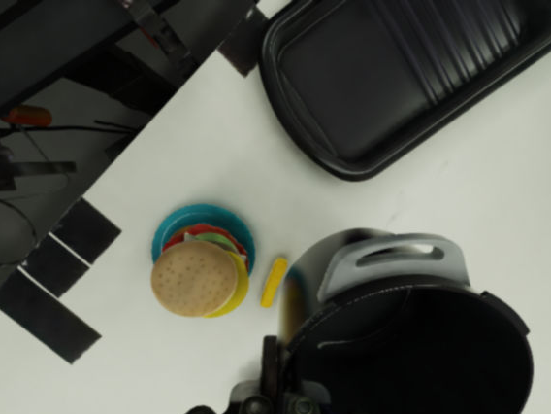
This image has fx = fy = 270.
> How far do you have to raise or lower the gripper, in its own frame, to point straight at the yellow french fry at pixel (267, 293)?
36 millimeters down
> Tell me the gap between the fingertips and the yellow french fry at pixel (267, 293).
131 millimeters
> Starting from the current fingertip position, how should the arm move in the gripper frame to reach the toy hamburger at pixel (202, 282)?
58 millimeters to the left, 6 millimeters up, 66 millimeters forward
